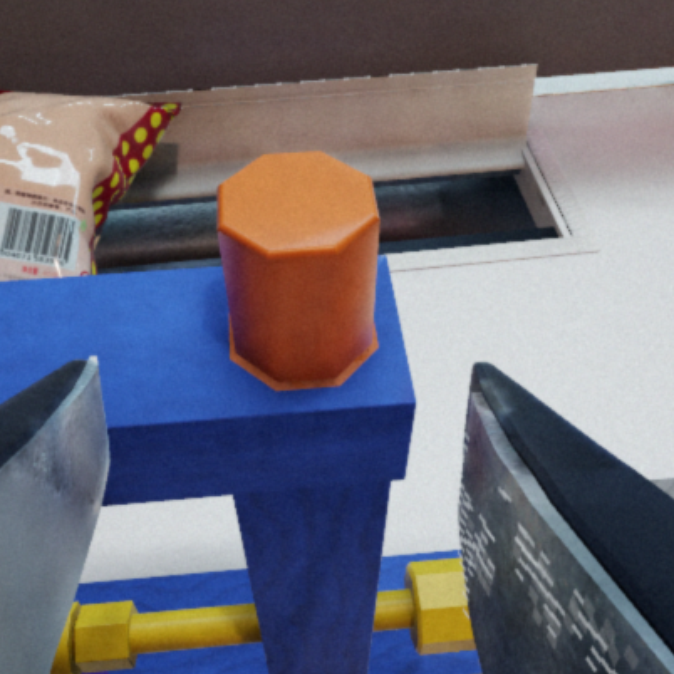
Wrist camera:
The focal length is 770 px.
- more remote of the spot at <621, 304> and the orange octagonal prism at <289, 307>: the spot at <621, 304>
- estimated 3D distance, the orange octagonal prism at <289, 307> to the spot at <223, 425>: 0.02 meters
- the spot at <378, 637>/the spot at <223, 425> farther from lens: the spot at <378, 637>
- viewer distance to the spot at <180, 287>: 0.12 meters
- depth reading for the spot at <359, 316>: 0.11 meters
- the spot at <114, 445> vs the spot at <155, 507> closest: the spot at <114, 445>
